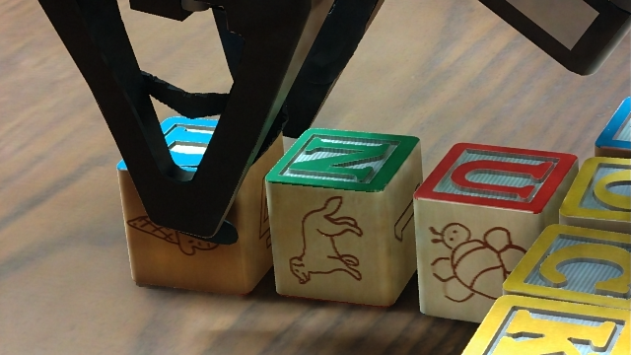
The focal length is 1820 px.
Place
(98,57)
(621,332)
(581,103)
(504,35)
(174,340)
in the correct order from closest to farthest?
(621,332) < (98,57) < (174,340) < (581,103) < (504,35)

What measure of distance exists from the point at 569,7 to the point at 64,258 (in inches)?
6.32

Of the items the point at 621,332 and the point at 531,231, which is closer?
the point at 621,332

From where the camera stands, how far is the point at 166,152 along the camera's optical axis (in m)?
0.400

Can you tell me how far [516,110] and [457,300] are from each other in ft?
0.386

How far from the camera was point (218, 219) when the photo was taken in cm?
40.0

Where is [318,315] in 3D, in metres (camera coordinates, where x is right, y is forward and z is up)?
(0.001, 0.415, -0.031)

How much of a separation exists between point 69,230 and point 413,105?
0.112m

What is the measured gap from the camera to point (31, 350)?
16.19 inches

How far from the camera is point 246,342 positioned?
407 mm

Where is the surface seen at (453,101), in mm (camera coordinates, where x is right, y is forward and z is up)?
(39, 520, 22)

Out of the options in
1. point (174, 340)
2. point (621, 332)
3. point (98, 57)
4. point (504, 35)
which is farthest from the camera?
point (504, 35)

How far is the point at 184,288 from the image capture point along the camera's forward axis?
43.0 centimetres

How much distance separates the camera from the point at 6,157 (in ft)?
1.669

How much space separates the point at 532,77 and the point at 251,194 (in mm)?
139

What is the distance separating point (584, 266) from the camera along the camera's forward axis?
365mm

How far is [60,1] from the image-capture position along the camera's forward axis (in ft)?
1.227

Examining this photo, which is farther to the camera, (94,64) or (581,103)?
(581,103)

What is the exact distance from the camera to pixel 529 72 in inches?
21.04

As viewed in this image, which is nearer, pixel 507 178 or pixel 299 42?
pixel 299 42

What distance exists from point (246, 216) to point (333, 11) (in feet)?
0.176

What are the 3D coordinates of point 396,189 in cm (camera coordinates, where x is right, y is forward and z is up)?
(1.8, 41.0, -0.3)

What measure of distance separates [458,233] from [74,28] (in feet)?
0.309
